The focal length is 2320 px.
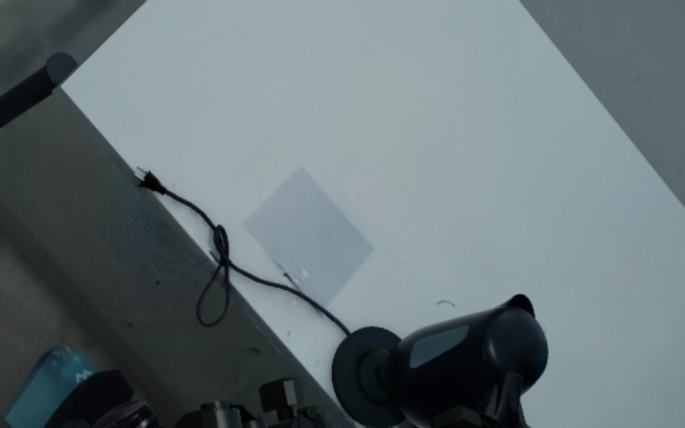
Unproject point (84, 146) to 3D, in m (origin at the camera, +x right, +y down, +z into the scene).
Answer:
(-0.458, -0.120, 4.131)

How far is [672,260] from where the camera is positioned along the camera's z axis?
3832 millimetres

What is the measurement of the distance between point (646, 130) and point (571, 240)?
1260 millimetres

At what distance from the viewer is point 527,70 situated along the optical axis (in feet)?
12.296

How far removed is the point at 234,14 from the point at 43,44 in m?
0.782

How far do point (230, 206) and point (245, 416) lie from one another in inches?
20.75

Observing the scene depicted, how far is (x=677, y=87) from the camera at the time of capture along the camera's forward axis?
5.009m

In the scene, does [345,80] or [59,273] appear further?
[59,273]

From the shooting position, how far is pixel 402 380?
334.8cm

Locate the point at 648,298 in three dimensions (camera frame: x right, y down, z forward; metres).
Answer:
(0.497, 0.138, 3.782)

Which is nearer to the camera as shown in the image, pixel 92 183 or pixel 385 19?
pixel 385 19

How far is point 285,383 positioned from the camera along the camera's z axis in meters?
3.223

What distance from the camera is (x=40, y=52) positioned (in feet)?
13.529

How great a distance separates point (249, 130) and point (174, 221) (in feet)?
0.647

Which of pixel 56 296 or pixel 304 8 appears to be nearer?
pixel 304 8

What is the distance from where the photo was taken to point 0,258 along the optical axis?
398.3 centimetres

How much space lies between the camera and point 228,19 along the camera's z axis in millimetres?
3433
